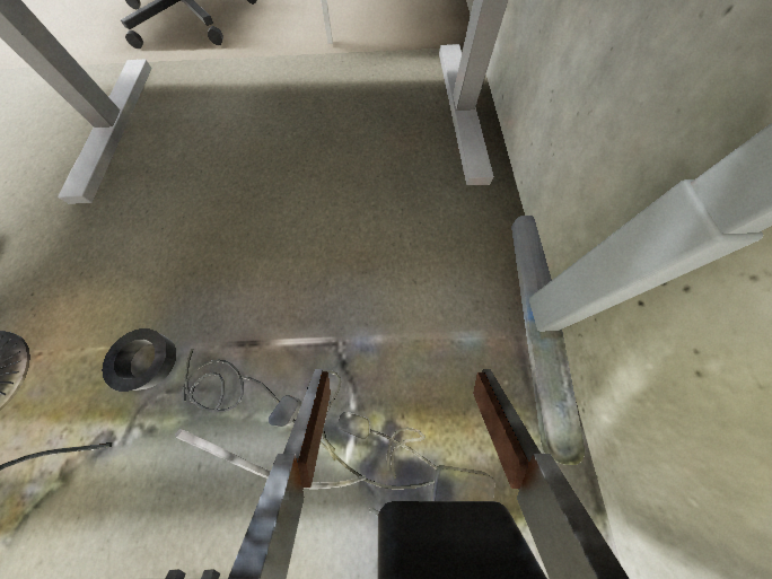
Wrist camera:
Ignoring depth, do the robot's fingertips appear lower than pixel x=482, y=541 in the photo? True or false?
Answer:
False
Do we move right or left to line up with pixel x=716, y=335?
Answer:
right
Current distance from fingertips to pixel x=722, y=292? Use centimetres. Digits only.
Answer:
43.6
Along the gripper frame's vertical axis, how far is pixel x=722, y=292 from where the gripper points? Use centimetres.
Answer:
3.9 down
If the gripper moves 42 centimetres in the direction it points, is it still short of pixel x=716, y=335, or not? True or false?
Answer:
False
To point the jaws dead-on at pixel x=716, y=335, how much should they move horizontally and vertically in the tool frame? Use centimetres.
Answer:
39.5 right and 8.9 down
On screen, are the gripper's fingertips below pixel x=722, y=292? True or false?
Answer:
True
